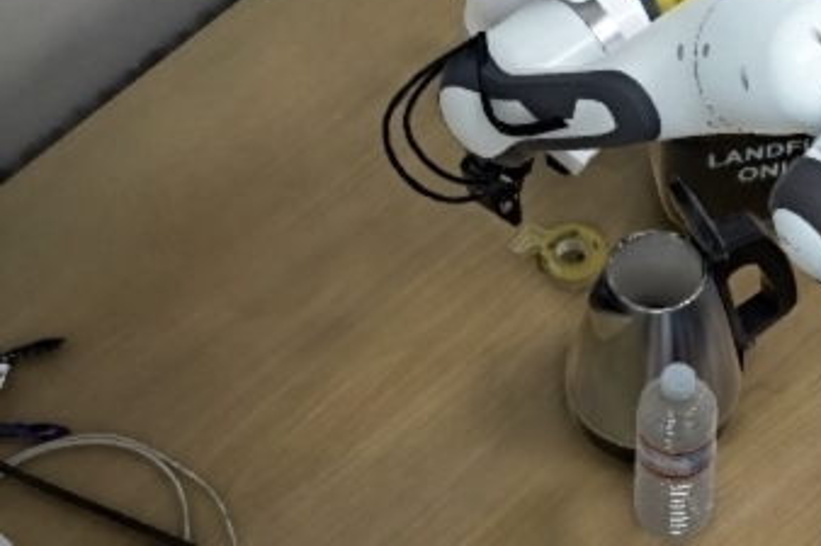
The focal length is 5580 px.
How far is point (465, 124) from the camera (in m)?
4.17
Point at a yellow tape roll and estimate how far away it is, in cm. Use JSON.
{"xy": [525, 243], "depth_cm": 461.9}
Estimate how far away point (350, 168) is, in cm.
468.0
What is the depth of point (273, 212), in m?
4.65
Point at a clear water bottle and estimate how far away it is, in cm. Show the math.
Location: (664, 486)
Opposite edges: (636, 458), (713, 460)
Apparent size = √((713 - 636)² + (460 - 458)²) = 77 px
Physical size ≈ 6.1 cm
Depth = focal length × physical size / apparent size = 5580 × 6.1 / 77 = 442.1 cm
